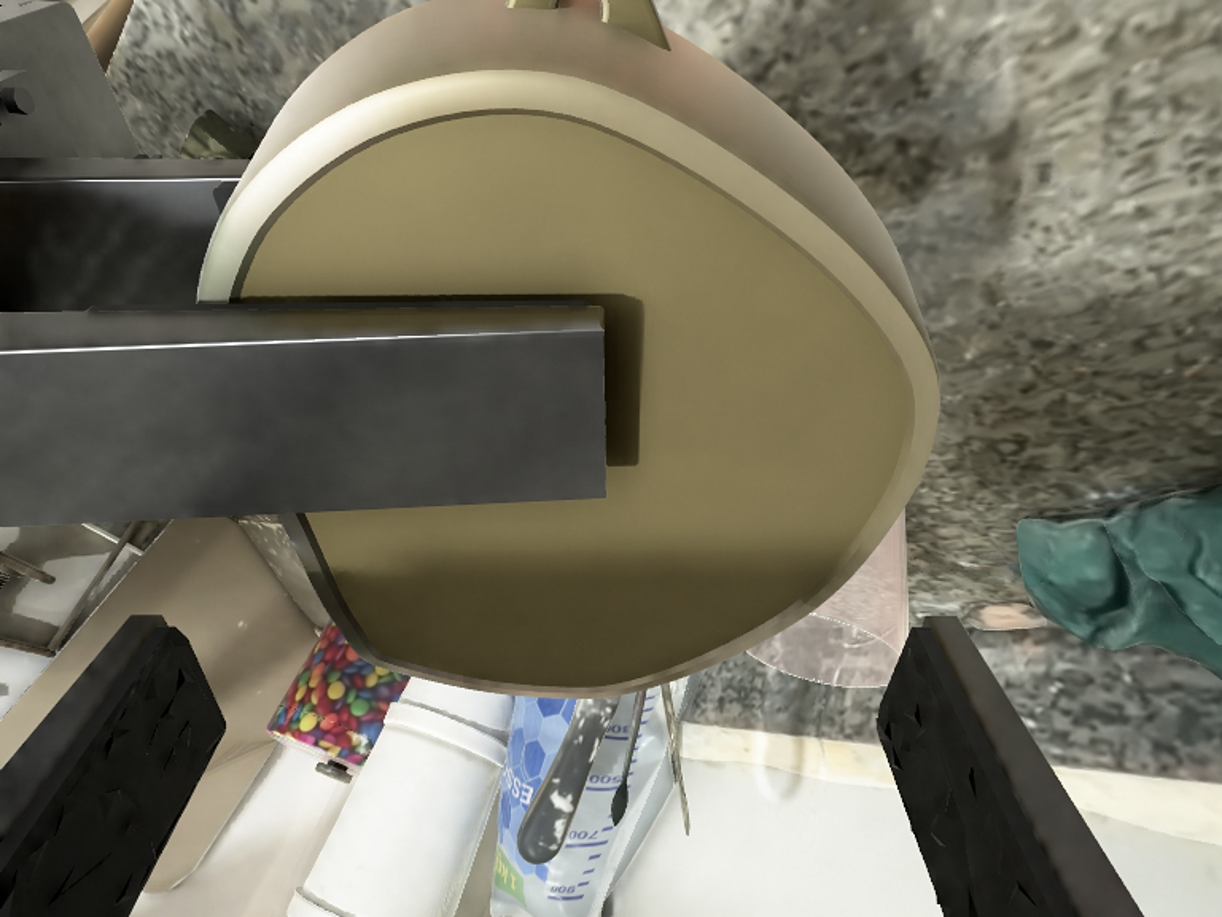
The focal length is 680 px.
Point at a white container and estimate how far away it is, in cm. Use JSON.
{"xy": [414, 811], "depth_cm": 49.5}
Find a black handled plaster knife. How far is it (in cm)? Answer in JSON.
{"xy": [565, 790], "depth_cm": 39.9}
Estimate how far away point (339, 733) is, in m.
0.58
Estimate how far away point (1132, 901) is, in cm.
6.1
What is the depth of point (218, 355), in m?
0.06
